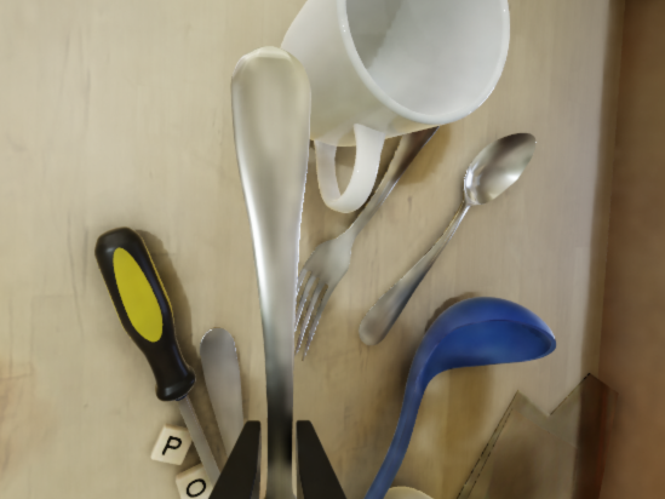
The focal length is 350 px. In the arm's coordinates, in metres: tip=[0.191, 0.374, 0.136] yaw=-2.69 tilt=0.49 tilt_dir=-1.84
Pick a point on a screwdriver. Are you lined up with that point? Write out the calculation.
Screwdriver: pixel (155, 326)
Spot straight below the gripper: (214, 308)
Error right in the picture ≈ -0.034 m
Error up in the picture ≈ 0.002 m
Picture right, in the arm's axes = (cos(yaw), sin(yaw)) = (cos(-2.69), sin(-2.69)) = (-0.900, -0.436)
Picture up, in the arm's axes = (-sin(yaw), cos(yaw)) = (0.436, -0.900)
Move = error right * picture right + error up * picture up = -0.034 * (-0.900, -0.436) + 0.002 * (0.436, -0.900) = (0.031, 0.013) m
New position = tip + move = (0.191, 0.374) + (0.031, 0.013) = (0.222, 0.387) m
Distance to move = sqrt(0.031^2 + 0.013^2) = 0.034 m
Lined up (within 0.02 m)? 0.034 >= 0.02, so no
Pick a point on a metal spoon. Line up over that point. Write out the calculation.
Metal spoon: pixel (502, 156)
Spot straight below the gripper: (214, 308)
Error right in the picture ≈ 0.219 m
Error up in the picture ≈ 0.099 m
Picture right, in the arm's axes = (cos(yaw), sin(yaw)) = (cos(-2.69), sin(-2.69)) = (-0.900, -0.436)
Picture up, in the arm's axes = (-sin(yaw), cos(yaw)) = (0.436, -0.900)
Move = error right * picture right + error up * picture up = 0.219 * (-0.900, -0.436) + 0.099 * (0.436, -0.900) = (-0.154, -0.185) m
New position = tip + move = (0.191, 0.374) + (-0.154, -0.185) = (0.037, 0.189) m
Distance to move = sqrt((-0.154)^2 + (-0.185)^2) = 0.241 m
Lined up before the move (within 0.02 m)? 0.241 >= 0.02, so no
